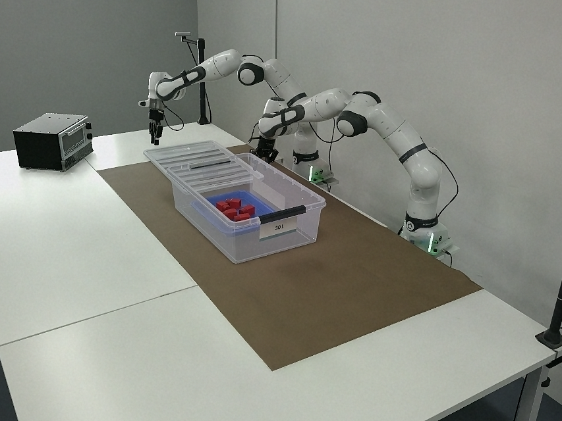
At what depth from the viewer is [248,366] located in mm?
1630

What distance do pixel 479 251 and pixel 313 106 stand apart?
3.464 ft

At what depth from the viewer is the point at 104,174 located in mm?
2796

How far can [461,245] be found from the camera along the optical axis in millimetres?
2878

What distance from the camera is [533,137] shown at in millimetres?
2414

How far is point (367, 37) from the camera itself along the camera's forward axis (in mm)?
3150

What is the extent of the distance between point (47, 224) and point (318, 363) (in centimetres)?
125.7

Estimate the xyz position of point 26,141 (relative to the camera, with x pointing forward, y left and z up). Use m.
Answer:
(2.759, 1.147, 0.310)

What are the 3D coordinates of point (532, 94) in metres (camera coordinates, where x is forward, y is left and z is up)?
(2.382, -0.975, 0.452)

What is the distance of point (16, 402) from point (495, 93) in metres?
2.078

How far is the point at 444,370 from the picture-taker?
163.7cm

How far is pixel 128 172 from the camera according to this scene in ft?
9.264

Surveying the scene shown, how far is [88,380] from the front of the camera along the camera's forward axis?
5.136ft

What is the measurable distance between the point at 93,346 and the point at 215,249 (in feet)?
2.020

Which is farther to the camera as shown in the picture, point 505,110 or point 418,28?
point 418,28

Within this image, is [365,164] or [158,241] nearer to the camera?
[158,241]

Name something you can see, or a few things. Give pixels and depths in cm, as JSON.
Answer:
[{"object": "oven", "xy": [48, 141], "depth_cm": 273.6}, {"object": "clear plastic box", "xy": [246, 239], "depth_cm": 205.1}]

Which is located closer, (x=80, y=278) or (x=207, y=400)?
(x=207, y=400)
